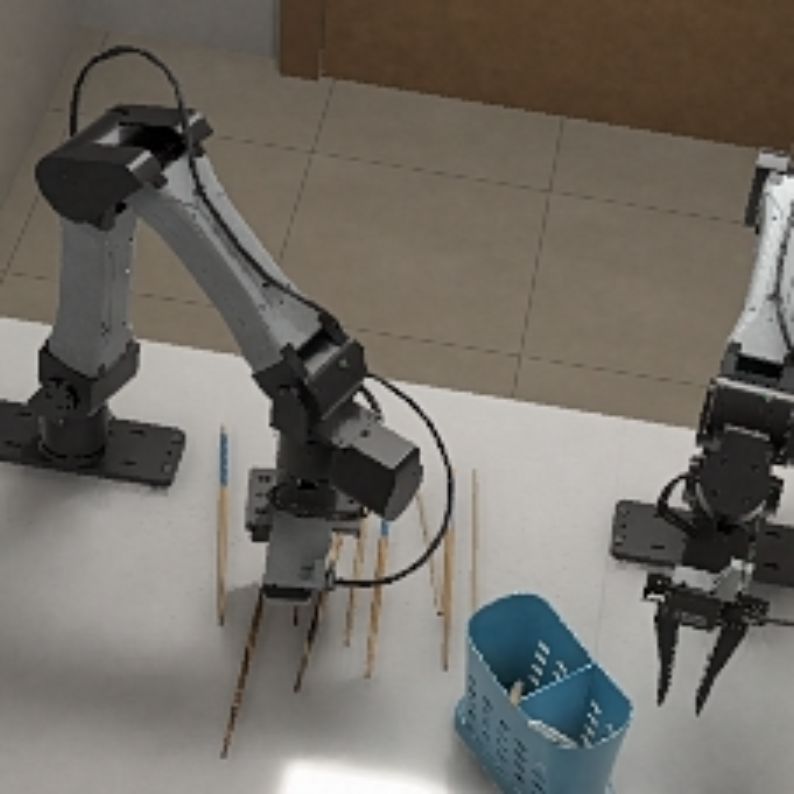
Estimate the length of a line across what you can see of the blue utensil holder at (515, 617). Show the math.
Actual span: about 18.4 cm
Edge pixels: (468, 618), (608, 786)
Span in pixels = sqrt((608 - 468)^2 + (786 - 618)^2) = 219 px
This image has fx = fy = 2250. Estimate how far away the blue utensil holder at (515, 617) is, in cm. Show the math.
Distance from the camera = focal length * actual span / span in pixels = 2250 * 18.4 / 219 = 189.0 cm
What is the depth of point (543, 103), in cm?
387.8
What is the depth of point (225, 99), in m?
3.81
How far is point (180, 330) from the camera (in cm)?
341.9
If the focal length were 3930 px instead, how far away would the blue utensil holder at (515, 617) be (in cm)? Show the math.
Distance from the camera = focal length * actual span / span in pixels = 3930 * 18.4 / 219 = 330.2 cm
